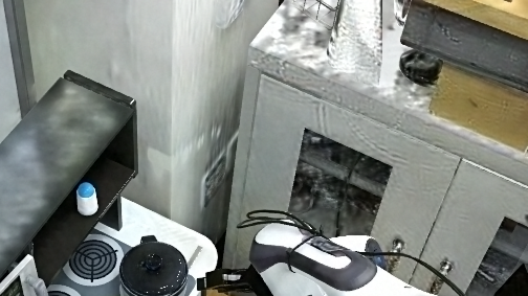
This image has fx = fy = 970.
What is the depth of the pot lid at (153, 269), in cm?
174.0
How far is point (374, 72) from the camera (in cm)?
180.5
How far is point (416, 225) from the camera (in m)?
2.020
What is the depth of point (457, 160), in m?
1.827
